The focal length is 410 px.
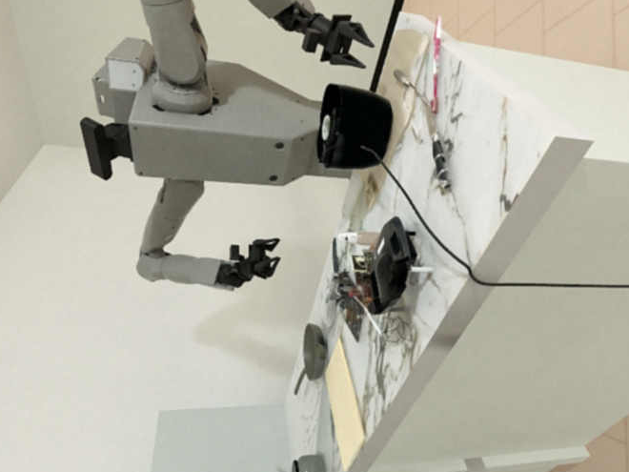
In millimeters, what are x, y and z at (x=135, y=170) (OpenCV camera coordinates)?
(-496, -183, 1131)

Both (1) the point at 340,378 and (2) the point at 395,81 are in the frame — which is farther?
(1) the point at 340,378

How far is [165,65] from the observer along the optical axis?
39.22 inches

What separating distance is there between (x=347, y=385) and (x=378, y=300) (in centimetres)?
47.1

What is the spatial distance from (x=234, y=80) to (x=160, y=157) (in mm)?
345

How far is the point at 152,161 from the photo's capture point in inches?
43.69

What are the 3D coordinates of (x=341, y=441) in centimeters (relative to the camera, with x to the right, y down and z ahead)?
(8.0, 60.6, 121.8)

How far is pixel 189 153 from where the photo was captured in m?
1.10

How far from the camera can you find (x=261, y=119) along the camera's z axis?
44.76 inches

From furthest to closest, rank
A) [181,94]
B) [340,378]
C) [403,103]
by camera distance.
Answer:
[340,378] > [181,94] > [403,103]

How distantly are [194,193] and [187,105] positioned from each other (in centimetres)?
33.8

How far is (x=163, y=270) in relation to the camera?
147.6 cm

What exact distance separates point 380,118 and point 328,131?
0.404ft

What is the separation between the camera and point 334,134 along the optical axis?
3.098 feet

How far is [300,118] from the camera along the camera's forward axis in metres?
1.18

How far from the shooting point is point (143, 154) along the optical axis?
109.0 cm

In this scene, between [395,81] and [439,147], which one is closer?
[439,147]

